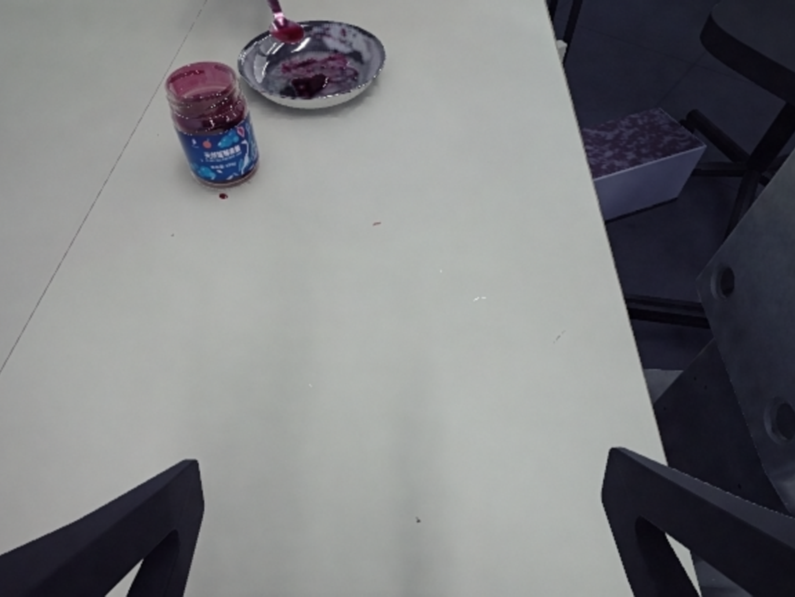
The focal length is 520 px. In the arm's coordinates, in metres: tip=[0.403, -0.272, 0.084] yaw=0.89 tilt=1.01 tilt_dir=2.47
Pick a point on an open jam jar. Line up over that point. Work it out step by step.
Open jam jar: pixel (228, 149)
Spot straight below the gripper: (393, 593)
Error right in the picture ≈ -0.120 m
Error up in the picture ≈ 0.293 m
Picture right, in the arm's axes = (cos(yaw), sin(yaw)) = (cos(0.89), sin(0.89)) = (0.629, 0.777)
Picture up, in the arm's axes = (-sin(yaw), cos(yaw)) = (-0.777, 0.629)
Move = error right × picture right + error up × picture up = -0.120 × (0.629, 0.777) + 0.293 × (-0.777, 0.629) = (-0.303, 0.091) m
Goal = tip + move = (0.403, -0.272) + (-0.303, 0.091) = (0.100, -0.181) m
Length of the move = √((-0.303)² + 0.091²) = 0.316 m
Already lined up (within 0.02 m)? 0.316 ≥ 0.02, so no
